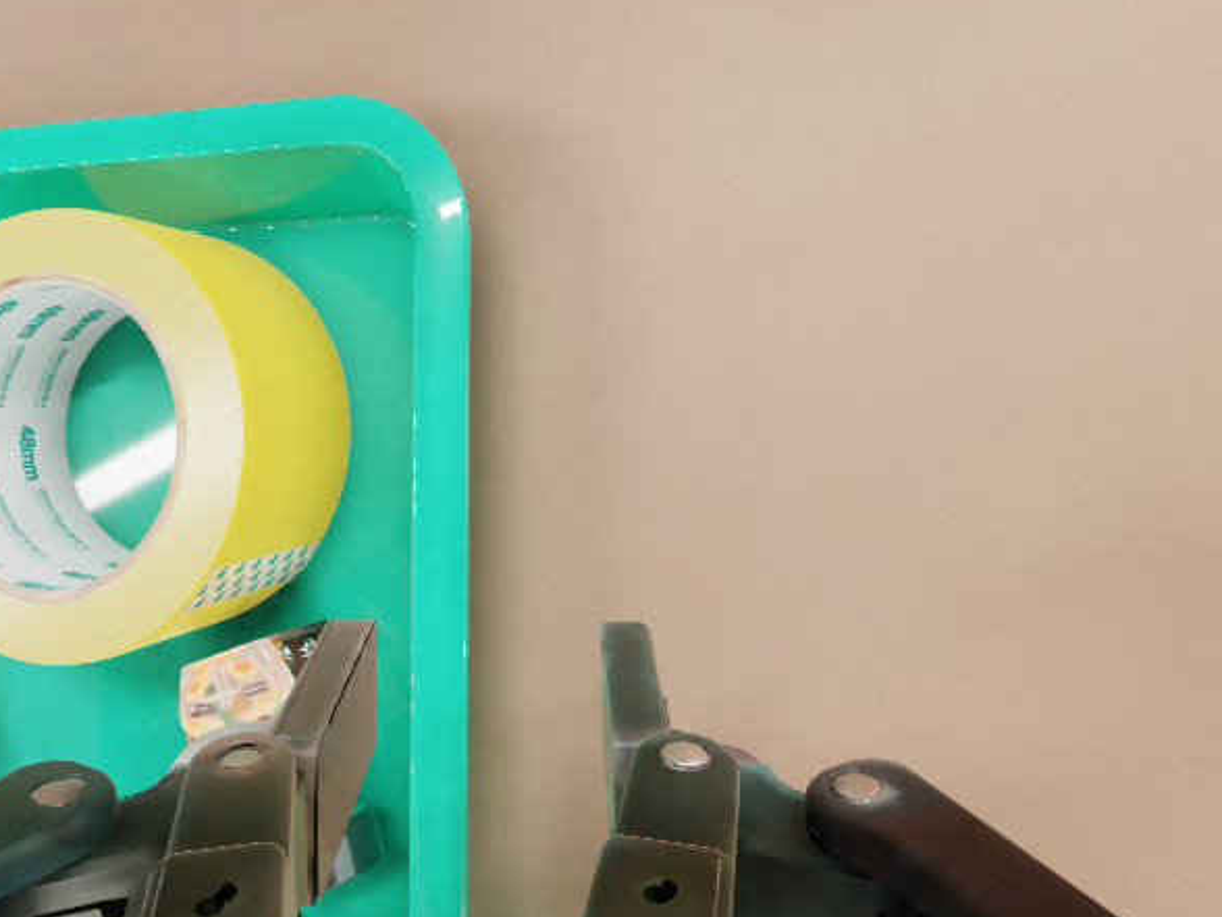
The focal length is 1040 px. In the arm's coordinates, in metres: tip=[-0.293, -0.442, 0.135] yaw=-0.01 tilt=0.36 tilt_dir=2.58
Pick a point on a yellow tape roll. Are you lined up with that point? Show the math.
Yellow tape roll: at (34, 329)
Going straight down, the gripper lands at: (646, 580)
Error right in the picture ~ -0.163 m
Error up in the picture ~ 0.064 m
Picture right, in the arm's axes = (cos(yaw), sin(yaw)) = (cos(-0.01), sin(-0.01)) = (1.000, -0.010)
Picture up, in the arm's axes = (-sin(yaw), cos(yaw)) = (0.010, 1.000)
Move = error right * picture right + error up * picture up = -0.163 * (1.000, -0.010) + 0.064 * (0.010, 1.000) = (-0.162, 0.066) m
New position = tip + move = (-0.293, -0.442) + (-0.162, 0.066) = (-0.455, -0.376) m
Distance to move = sqrt((-0.162)**2 + 0.066**2) = 0.175 m
Lined up (within 0.02 m)? 0.175 >= 0.02, so no
